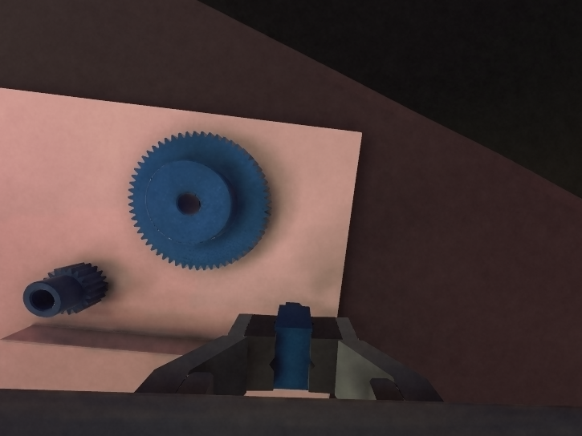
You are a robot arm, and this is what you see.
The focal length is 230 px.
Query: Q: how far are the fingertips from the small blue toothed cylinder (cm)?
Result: 9.8 cm.
